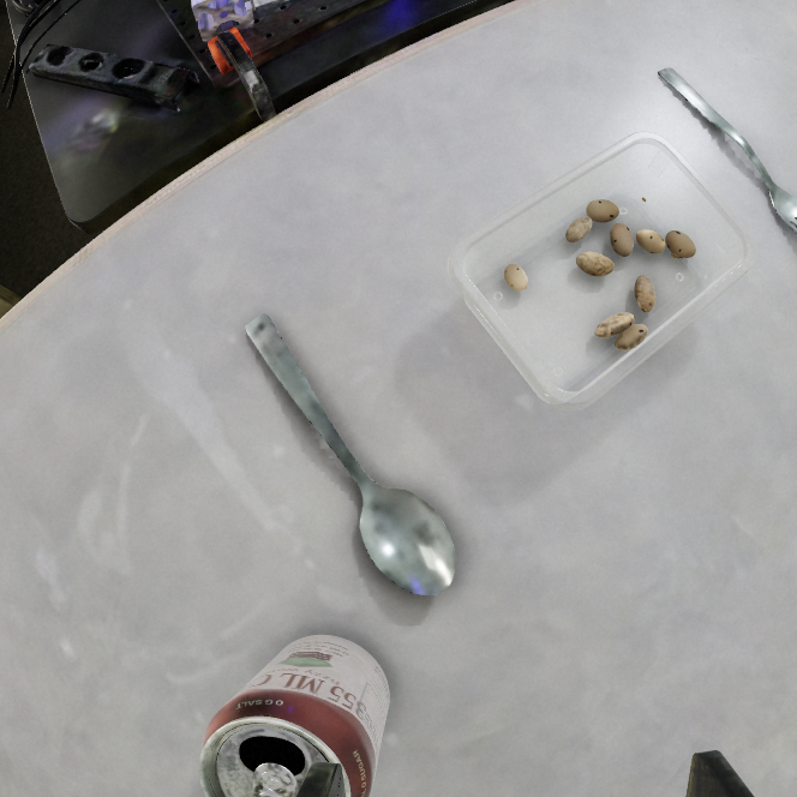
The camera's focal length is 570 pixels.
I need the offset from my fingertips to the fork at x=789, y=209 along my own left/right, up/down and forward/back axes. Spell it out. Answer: right: two hundred eleven millimetres / up: two hundred thirty-seven millimetres / forward: two hundred eleven millimetres
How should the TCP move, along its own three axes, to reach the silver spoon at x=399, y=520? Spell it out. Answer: left: fifty-one millimetres / up: forty millimetres / forward: one hundred sixty-two millimetres
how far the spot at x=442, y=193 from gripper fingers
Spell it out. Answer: three hundred four millimetres
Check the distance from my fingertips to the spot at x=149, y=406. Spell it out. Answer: two hundred seventy-seven millimetres
